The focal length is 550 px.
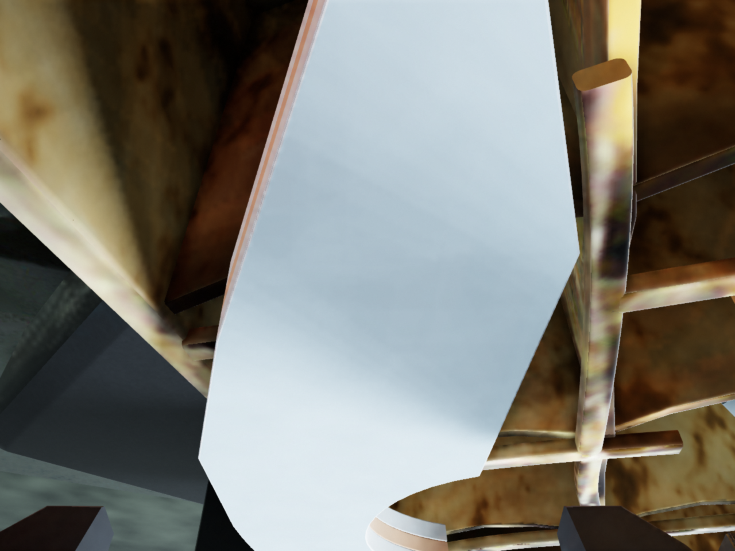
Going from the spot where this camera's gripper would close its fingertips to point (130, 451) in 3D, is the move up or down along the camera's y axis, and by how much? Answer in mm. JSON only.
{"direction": "down", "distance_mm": 168}

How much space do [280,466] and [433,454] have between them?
2.8 cm

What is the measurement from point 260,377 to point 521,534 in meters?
0.144

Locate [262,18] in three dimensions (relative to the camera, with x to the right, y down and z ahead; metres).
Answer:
(-0.030, -0.073, 0.156)

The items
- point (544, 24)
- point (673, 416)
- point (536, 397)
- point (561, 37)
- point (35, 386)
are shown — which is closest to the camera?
point (544, 24)

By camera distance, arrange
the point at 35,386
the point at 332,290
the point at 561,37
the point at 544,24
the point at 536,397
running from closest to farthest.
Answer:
1. the point at 544,24
2. the point at 332,290
3. the point at 561,37
4. the point at 536,397
5. the point at 35,386

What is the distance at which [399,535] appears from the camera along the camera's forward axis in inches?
6.14

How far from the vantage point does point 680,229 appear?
0.152m

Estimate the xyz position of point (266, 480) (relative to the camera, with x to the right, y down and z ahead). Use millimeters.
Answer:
(-19, 39, 104)

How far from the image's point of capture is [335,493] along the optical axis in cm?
11.0

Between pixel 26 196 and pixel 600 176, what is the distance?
0.234 ft

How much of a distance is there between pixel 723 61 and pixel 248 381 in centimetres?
8.3

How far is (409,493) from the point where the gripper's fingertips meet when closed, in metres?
0.021

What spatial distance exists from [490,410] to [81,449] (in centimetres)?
65.7

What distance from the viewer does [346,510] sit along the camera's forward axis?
4.63 inches

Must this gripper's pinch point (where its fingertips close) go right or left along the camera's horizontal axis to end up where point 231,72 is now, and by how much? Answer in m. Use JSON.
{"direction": "left", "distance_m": 0.028}

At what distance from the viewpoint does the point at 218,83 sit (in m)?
0.127

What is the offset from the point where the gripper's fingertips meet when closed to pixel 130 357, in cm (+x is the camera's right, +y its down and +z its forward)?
(-20.1, 3.9, 37.8)

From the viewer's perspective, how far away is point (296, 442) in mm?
92

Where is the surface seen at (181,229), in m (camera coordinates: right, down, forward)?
(-0.034, -0.008, 0.099)

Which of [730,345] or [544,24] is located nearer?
[544,24]

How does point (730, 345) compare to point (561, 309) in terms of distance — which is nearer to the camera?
point (730, 345)

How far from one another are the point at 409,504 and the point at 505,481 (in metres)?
0.036

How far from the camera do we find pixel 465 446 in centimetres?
9.5

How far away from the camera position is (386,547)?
0.148 m

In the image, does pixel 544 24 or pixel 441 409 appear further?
pixel 441 409

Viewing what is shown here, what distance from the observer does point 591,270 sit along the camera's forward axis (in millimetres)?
79
